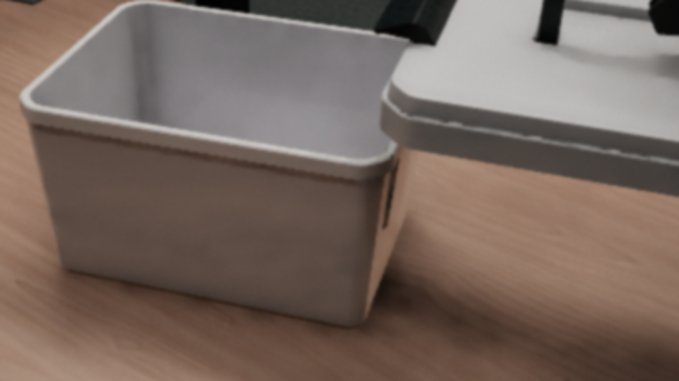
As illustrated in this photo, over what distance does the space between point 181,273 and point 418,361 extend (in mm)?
162

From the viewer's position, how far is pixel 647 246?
759 mm

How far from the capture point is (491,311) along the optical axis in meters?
0.690

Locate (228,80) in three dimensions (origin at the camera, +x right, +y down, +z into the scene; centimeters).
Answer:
(-8.2, -8.2, 78.0)

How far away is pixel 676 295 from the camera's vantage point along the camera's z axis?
712 mm

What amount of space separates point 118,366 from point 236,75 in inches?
9.71

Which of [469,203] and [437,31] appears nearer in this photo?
[437,31]

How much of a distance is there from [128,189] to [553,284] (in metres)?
0.291

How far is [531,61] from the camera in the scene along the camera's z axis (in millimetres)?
539

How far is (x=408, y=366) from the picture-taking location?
64.2 cm

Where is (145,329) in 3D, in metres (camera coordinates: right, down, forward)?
(-0.122, 0.088, 0.661)

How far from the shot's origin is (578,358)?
2.149 feet

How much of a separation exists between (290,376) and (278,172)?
0.407 feet

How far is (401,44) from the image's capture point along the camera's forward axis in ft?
2.399

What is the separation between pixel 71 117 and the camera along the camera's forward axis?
2.040ft

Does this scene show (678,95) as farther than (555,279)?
No

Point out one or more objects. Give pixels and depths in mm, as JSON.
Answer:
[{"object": "white plastic box", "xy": [208, 186], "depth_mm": 627}]

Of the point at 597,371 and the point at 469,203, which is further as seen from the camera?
the point at 469,203
